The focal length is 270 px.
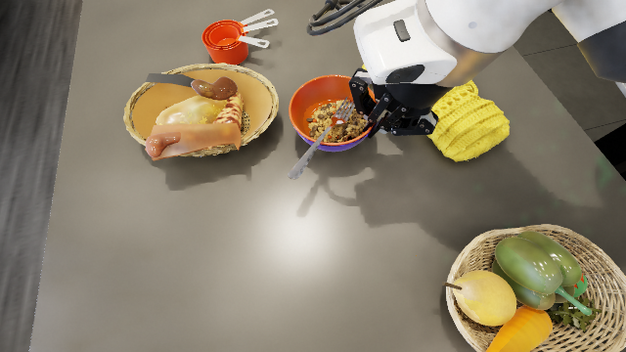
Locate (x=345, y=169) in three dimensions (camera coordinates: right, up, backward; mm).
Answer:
(57, 11, -481)

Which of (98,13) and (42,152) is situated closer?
(98,13)

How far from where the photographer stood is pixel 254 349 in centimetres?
36.7

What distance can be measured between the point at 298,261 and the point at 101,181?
37.0 centimetres

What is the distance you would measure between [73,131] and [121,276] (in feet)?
1.015

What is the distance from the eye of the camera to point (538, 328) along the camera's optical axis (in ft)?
1.071

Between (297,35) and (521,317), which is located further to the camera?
(297,35)

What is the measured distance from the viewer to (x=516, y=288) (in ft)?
1.136

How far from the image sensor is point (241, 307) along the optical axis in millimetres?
389

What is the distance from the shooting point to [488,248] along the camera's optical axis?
1.280ft

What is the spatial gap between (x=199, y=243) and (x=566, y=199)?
1.966 ft

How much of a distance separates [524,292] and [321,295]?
25.7 centimetres

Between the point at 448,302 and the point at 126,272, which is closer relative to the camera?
the point at 448,302

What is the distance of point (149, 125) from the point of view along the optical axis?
1.582 feet

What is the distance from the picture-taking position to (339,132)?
0.453 m

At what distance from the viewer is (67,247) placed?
16.80 inches

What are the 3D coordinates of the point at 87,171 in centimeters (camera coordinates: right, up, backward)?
(-39.7, 0.8, -48.4)
